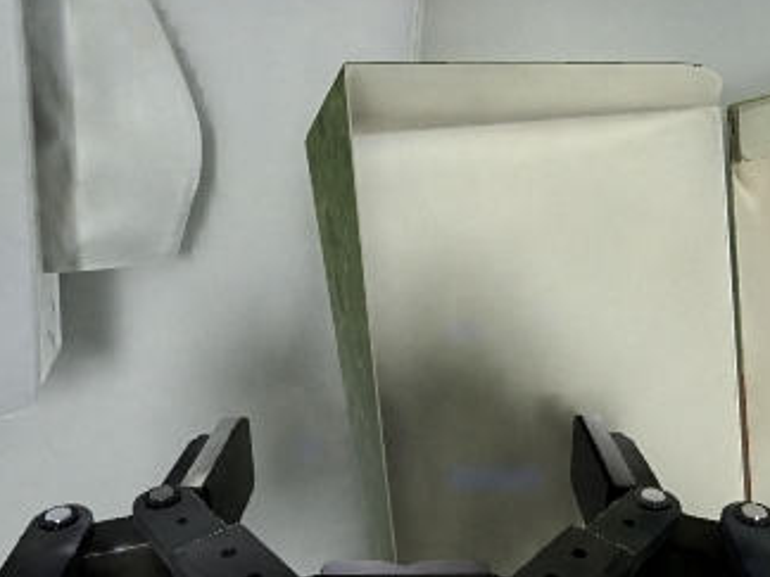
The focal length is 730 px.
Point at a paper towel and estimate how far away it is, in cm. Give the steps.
Position in the image: (134, 172)
Endpoints: (31, 90), (184, 81)
Size in the image = sqrt((184 - 31)^2 + (90 - 81)^2) = 153 px
True size ≈ 6.6 cm
Depth = focal length * true size / size in the image = 730 * 6.6 / 153 = 31.5 cm
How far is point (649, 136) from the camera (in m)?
0.235
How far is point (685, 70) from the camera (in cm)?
20.9
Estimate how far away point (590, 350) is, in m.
0.230
